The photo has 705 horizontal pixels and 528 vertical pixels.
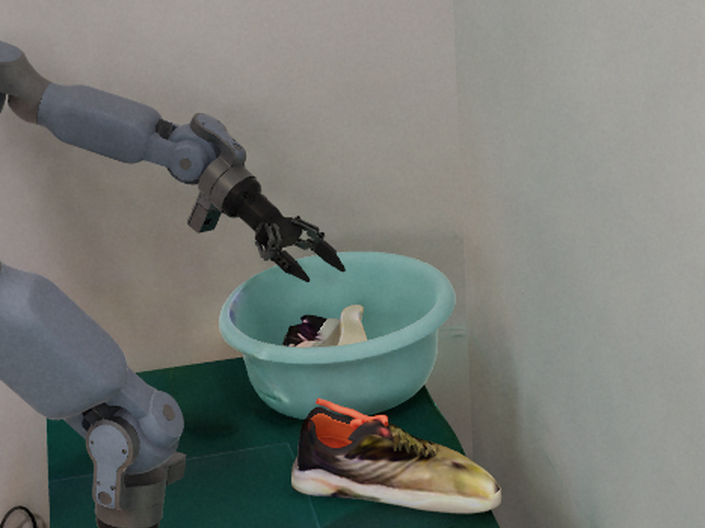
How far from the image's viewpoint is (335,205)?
2.848m

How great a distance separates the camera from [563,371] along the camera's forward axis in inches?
93.61

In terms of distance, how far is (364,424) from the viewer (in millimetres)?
2266

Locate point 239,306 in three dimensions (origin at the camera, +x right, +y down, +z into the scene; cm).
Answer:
(-17.8, 6.8, 255.4)

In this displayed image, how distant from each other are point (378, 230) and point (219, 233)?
28.2cm

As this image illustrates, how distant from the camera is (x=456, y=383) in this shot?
9.942 feet

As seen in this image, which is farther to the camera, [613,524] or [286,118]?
[286,118]

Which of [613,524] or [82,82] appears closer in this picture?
[613,524]

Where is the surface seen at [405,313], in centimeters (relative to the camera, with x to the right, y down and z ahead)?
(8.5, 8.0, 264.1)

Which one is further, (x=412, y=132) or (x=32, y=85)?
(x=412, y=132)

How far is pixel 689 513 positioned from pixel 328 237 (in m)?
1.094

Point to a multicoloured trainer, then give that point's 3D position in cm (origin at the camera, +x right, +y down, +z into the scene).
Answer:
(390, 466), at (5.2, 27.9, 223.5)

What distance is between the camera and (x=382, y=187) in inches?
112.25

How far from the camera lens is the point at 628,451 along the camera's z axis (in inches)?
83.49

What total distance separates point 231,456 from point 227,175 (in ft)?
1.383

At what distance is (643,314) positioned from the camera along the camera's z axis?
1.987 meters

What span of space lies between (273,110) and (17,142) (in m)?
0.437

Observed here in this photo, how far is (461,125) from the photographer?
2.814 m
